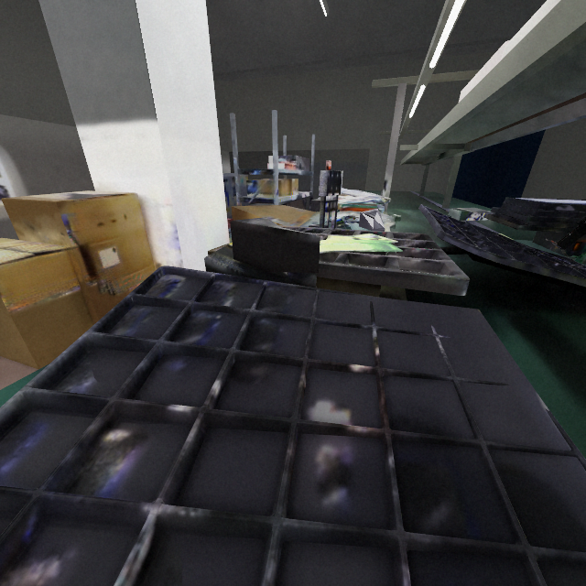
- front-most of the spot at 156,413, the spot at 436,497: The spot at 436,497.
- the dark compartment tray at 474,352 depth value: 329 millimeters.
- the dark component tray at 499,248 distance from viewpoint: 649 millimeters.
